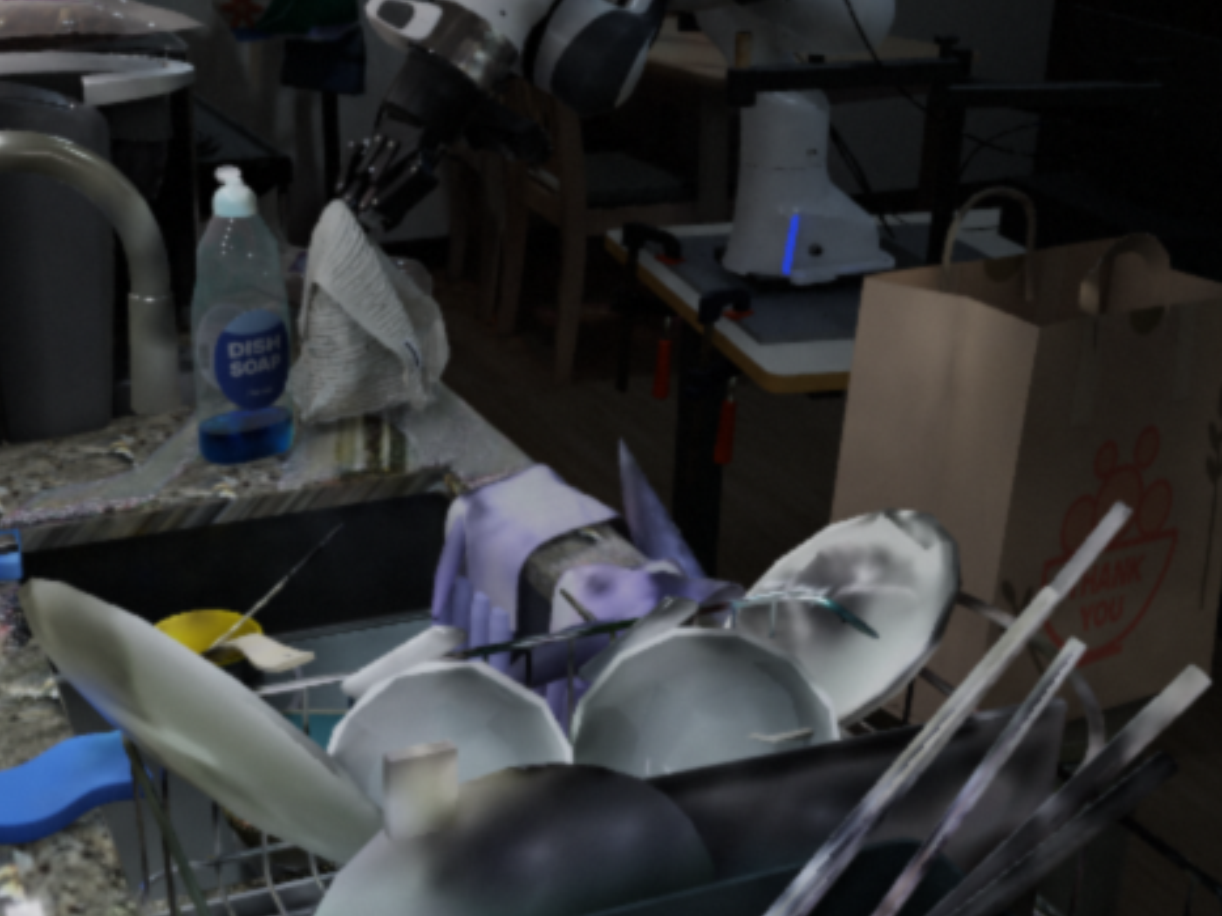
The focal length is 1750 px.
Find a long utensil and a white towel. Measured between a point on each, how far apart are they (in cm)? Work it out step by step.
Long utensil: at (1108, 765), depth ≈ 65.0 cm
White towel: at (372, 336), depth ≈ 153.7 cm
Gap in the image plane ≈ 39.0 cm
Depth gap = 153.7 − 65.0 = 88.7 cm
Distance = √(gap in the image plane² + depth gap²) = √(39.0² + 88.7²) = 96.9 cm
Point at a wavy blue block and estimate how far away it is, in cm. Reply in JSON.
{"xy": [56, 783], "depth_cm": 98.9}
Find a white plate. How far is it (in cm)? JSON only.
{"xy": [328, 807], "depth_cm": 67.8}
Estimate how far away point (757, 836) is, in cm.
71.3
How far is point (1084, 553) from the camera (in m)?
0.659
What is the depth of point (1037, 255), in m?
1.500
